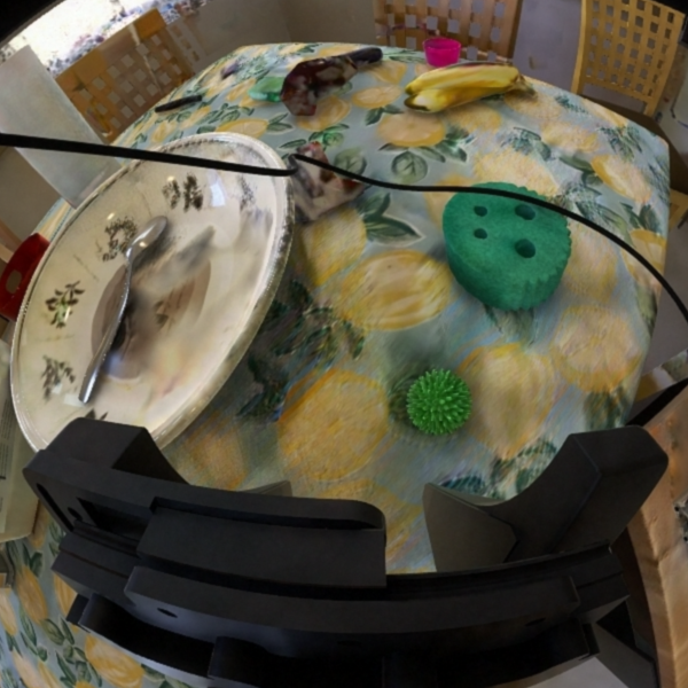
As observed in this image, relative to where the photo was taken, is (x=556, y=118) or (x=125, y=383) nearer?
(x=125, y=383)

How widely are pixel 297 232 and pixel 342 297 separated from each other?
82 mm

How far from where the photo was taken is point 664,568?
0.411 ft

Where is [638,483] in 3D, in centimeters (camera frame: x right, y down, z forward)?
(5.0, 2.4, 3.9)

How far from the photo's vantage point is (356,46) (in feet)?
1.48

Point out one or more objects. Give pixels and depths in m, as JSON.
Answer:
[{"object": "small green ball", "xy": [427, 396], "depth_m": 0.184}, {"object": "bananas", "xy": [466, 83], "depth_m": 0.290}, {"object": "chair", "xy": [70, 79], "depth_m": 0.491}]

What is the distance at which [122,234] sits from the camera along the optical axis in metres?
0.32

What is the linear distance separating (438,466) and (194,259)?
0.27m

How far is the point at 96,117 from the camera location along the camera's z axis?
1.957ft

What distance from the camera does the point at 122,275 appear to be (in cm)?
30.9

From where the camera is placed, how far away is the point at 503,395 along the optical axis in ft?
0.67

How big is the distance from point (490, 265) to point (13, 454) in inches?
17.70

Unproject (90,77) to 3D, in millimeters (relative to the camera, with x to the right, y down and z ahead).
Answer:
(-692, -716, 536)

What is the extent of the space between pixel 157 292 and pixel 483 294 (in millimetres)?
279

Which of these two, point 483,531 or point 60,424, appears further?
point 60,424

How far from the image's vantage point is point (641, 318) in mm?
197

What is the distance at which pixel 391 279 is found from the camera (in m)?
0.25

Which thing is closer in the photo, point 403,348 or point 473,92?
point 403,348
